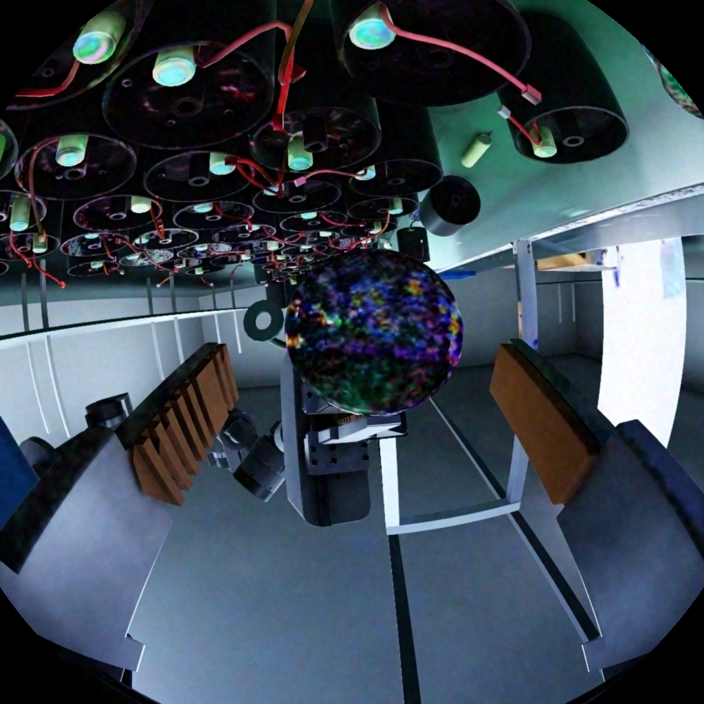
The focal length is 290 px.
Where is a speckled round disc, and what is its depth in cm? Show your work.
Pixel: (367, 334)
Edges: (307, 274), (440, 388)
Apparent span = √((440 − 307)² + (388 − 274)²) = 175 px
Real span ≈ 7.3 cm
Depth = focal length × real span ÷ apparent span = 290 × 7.3 ÷ 175 = 12.1 cm
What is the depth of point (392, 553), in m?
0.872
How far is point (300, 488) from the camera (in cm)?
16.8
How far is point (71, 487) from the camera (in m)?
0.022
